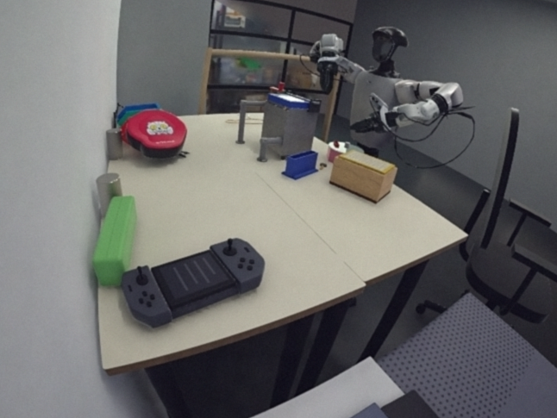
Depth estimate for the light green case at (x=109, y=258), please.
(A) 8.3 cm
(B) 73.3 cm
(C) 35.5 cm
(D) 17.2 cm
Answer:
(C)
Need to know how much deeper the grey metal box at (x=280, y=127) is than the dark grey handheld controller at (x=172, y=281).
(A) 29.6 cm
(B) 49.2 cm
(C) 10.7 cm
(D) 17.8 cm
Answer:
(B)
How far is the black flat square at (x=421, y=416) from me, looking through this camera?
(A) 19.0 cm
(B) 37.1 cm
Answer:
(B)
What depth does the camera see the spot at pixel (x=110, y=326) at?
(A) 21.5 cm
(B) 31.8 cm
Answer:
(B)
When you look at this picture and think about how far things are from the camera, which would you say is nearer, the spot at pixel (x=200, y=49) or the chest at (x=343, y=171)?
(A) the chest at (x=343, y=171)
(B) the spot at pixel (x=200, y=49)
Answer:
(A)
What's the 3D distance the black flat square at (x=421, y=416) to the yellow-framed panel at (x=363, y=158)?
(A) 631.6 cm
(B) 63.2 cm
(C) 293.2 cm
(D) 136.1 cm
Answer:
(B)
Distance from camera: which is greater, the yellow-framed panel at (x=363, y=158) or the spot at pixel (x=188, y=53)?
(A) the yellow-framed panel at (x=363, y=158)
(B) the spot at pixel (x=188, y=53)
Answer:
(B)
